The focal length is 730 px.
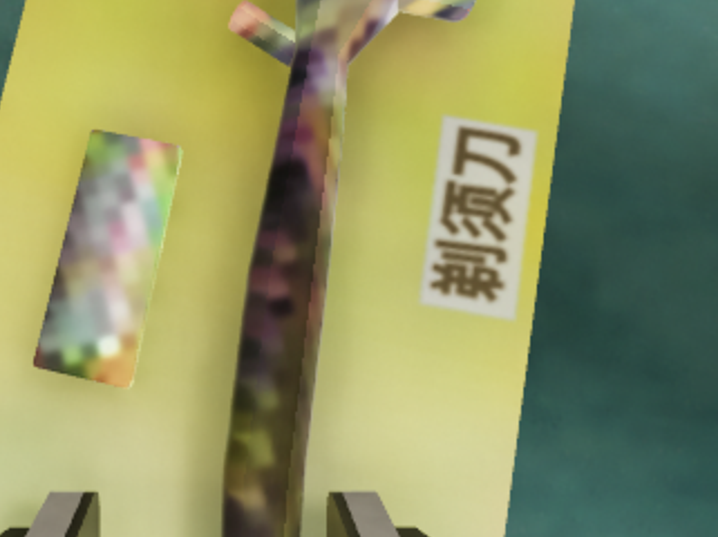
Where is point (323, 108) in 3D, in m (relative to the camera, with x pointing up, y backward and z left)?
(0.025, -0.113, 0.006)

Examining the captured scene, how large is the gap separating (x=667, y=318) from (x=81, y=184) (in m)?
0.173

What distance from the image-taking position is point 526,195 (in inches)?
5.08

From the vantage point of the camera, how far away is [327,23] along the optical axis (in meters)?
0.113

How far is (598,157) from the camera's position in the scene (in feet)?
0.737

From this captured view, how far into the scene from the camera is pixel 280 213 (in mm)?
110

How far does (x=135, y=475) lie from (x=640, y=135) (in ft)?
0.582

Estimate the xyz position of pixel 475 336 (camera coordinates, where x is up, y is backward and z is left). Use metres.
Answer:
(-0.011, -0.125, -0.018)

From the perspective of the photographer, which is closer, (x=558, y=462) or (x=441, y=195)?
(x=441, y=195)

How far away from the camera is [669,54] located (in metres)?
0.231

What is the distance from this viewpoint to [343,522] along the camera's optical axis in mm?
102

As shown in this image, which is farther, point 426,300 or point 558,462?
point 558,462

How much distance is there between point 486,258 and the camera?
0.416 ft

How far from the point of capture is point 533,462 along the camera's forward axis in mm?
214

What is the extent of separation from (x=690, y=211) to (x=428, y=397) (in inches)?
5.45

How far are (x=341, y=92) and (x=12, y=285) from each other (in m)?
0.062

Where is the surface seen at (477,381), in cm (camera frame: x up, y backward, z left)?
(-1.8, -12.5, -1.8)

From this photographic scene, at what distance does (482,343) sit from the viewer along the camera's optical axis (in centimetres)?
12.6

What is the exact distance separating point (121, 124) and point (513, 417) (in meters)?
0.080

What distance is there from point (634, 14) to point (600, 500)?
0.456ft
